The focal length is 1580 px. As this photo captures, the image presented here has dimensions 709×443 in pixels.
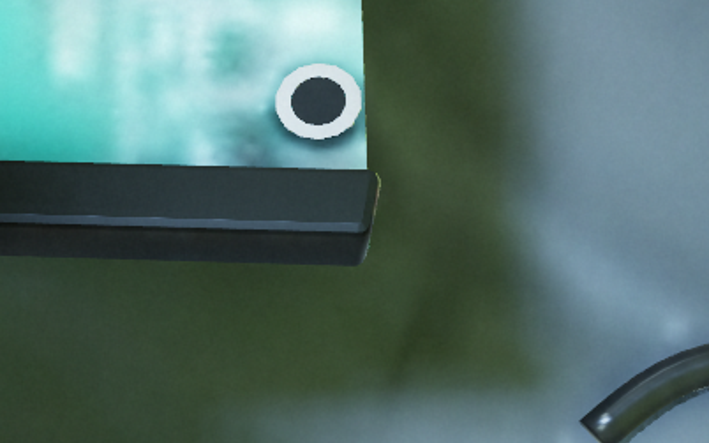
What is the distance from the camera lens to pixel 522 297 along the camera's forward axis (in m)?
0.221

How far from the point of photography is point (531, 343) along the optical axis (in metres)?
0.219

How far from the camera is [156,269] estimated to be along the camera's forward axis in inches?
8.89

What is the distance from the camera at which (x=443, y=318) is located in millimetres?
221

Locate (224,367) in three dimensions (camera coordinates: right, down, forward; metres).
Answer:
(-0.018, 0.021, 0.221)

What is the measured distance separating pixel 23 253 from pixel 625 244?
3.95 inches

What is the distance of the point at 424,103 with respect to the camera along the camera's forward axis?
23.2cm

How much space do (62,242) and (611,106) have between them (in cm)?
10.6

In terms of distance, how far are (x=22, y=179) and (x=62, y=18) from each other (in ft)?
0.075

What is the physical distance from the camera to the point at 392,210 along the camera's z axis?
227 mm

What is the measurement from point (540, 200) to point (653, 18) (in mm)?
33

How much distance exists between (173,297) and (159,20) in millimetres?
70

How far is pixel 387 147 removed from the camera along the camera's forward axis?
23.0 centimetres

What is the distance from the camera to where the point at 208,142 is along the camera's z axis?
15.6 centimetres

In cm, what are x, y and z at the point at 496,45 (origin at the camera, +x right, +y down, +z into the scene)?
(2.1, -2.6, 23.4)

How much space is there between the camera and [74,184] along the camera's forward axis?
5.75 inches

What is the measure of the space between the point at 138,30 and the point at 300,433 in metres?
0.075

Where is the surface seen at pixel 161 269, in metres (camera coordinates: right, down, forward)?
(-0.028, 0.007, 0.226)
